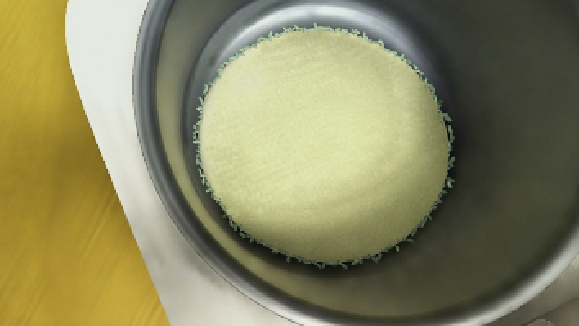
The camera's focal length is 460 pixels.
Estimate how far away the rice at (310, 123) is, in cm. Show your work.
True size ≈ 15.9 cm
Endpoints: (258, 39), (389, 248)
Size in the image = √((389 - 258)² + (248 - 39)²) = 247 px
Depth = focal length · true size / size in the image = 460 · 15.9 / 247 = 29.6 cm
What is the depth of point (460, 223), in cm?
26.6
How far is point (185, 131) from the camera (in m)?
0.291
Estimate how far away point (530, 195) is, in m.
0.220
